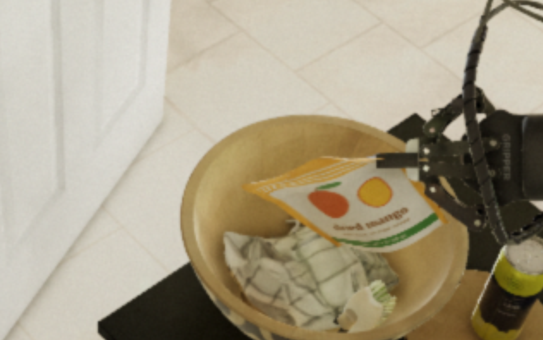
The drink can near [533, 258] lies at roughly 4ft from the camera.
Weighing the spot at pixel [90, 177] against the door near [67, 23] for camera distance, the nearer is the door near [67, 23].
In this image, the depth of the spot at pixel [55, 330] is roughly 7ft.
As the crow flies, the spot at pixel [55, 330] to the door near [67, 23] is 2ft.
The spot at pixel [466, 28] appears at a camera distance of 9ft.
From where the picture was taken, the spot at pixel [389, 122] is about 8ft away.
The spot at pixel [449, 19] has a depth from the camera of 9ft.
